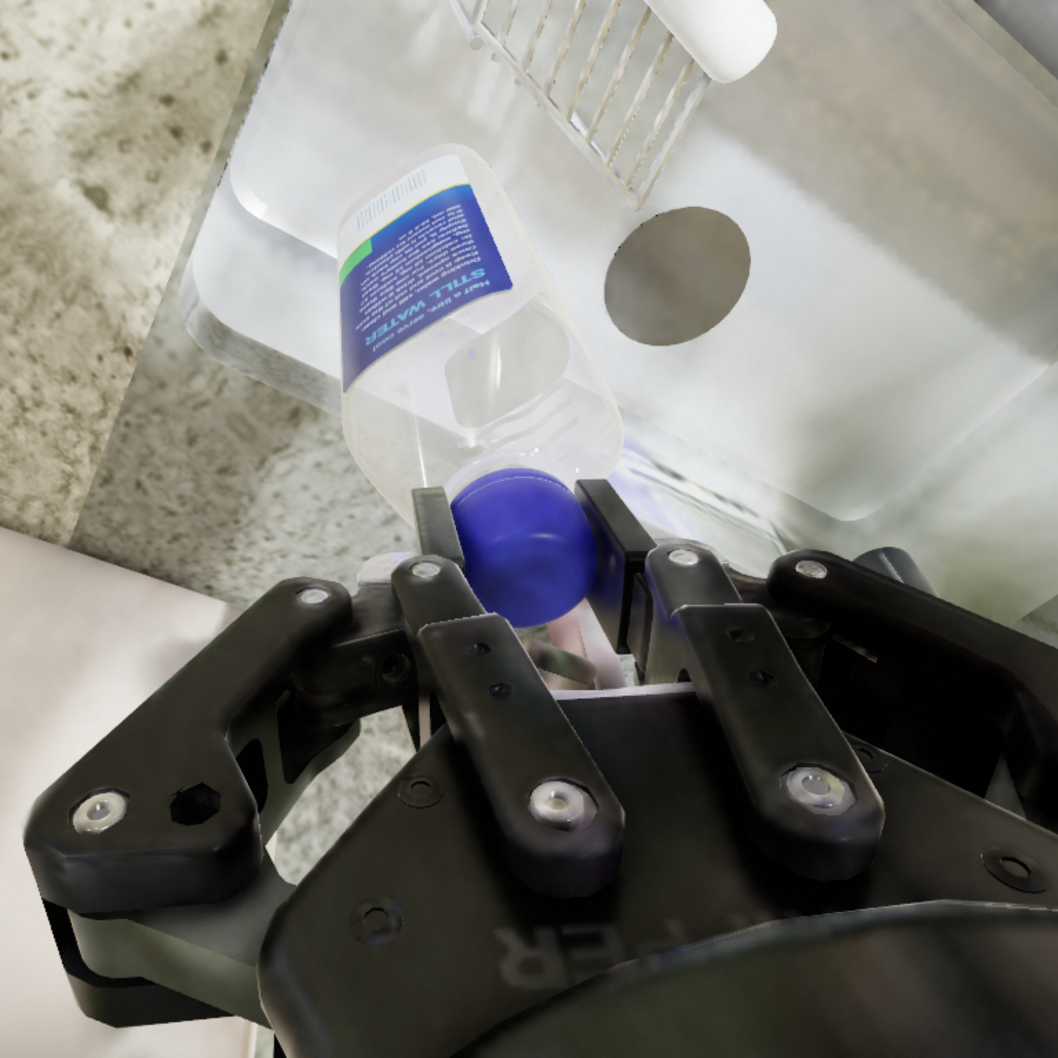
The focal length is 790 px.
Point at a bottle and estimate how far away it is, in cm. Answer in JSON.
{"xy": [467, 351], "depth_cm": 17.0}
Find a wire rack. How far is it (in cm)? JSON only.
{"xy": [475, 33], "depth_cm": 33.8}
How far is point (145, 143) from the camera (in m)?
0.325
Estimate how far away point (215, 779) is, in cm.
8.6
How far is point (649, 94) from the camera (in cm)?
51.5
